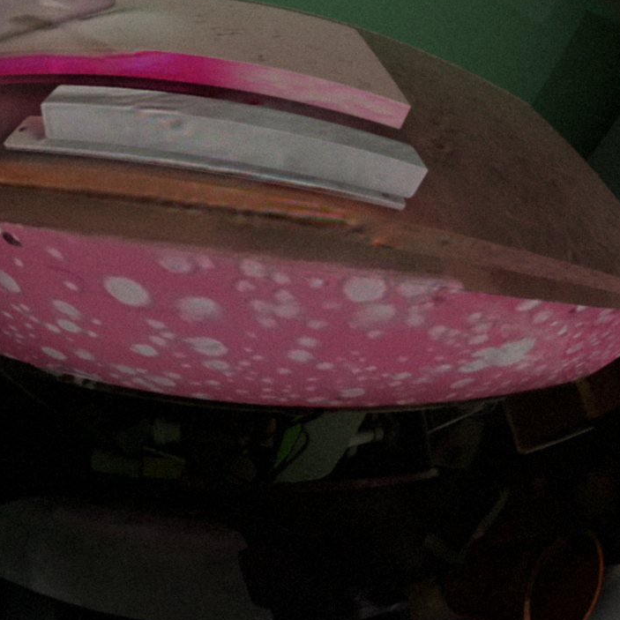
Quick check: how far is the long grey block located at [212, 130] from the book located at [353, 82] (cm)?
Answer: About 8.5 cm.
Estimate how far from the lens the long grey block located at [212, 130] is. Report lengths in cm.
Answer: About 9.9 cm.
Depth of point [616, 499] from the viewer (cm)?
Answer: About 66.3 cm.
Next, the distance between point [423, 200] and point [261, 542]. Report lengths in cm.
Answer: About 46.3 cm.
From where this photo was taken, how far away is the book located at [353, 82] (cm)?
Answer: About 13.9 cm.
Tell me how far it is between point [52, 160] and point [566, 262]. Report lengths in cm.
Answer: About 25.4 cm.
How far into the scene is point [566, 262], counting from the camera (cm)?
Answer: About 15.4 cm.
